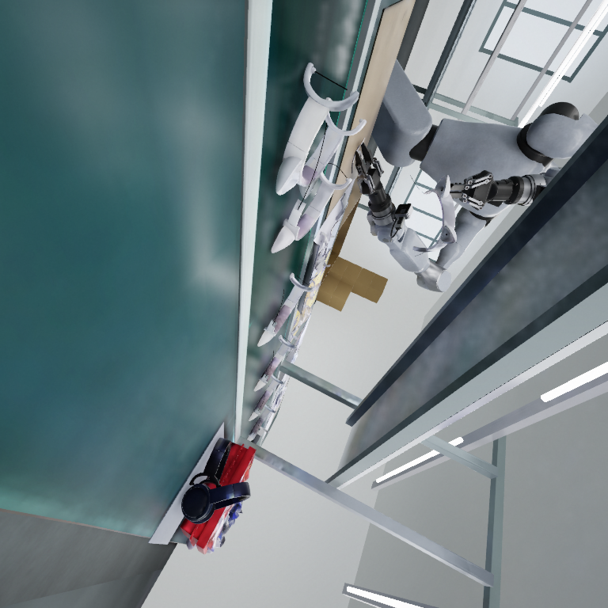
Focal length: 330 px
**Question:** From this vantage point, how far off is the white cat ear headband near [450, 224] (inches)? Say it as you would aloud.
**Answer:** thirty-one inches

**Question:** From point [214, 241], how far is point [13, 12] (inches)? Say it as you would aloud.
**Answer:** nine inches

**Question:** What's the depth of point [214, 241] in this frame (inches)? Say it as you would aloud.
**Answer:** fourteen inches

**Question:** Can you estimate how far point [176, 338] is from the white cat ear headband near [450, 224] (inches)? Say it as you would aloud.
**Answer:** twenty-seven inches

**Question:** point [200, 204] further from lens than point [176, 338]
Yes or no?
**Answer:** no

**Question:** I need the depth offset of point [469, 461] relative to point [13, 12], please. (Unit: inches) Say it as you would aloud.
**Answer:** forty-seven inches

